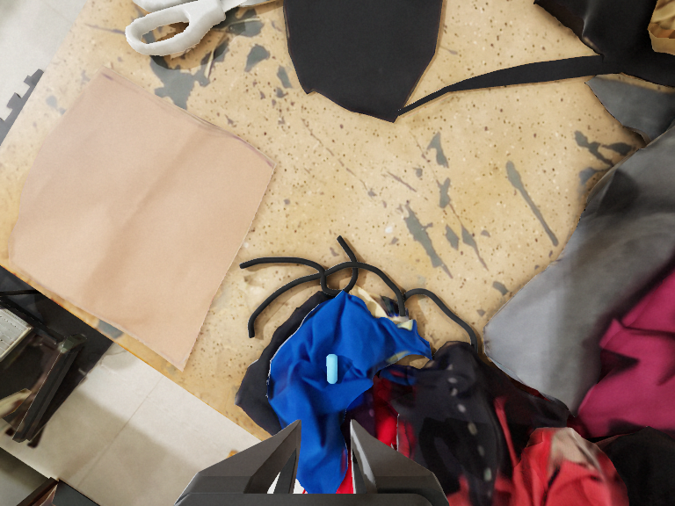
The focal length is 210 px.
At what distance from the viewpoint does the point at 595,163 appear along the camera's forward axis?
0.227m

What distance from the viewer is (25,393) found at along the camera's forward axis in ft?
3.227

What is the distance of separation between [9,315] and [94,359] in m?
0.387

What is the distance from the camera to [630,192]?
200 millimetres

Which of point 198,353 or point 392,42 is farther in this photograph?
point 198,353

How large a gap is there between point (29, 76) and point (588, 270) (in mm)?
1957

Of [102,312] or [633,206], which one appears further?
[102,312]

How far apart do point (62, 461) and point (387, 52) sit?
2.156 meters

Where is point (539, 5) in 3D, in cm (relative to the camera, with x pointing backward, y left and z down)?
(-21.3, -20.3, -24.9)

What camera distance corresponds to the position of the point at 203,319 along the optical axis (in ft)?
0.764

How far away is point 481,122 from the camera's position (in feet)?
0.733

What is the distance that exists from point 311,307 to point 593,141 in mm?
349

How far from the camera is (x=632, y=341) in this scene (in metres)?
0.171

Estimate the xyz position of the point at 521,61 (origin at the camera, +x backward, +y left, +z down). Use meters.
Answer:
(-0.219, -0.190, -0.197)

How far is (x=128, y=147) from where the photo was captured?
0.730ft

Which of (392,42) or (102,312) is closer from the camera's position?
(392,42)

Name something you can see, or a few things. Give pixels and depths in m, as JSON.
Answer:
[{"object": "folded grey fabric", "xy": [563, 331], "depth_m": 0.191}, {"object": "royal blue scrap", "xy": [350, 339], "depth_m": 0.212}]

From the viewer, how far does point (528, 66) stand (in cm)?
21.8
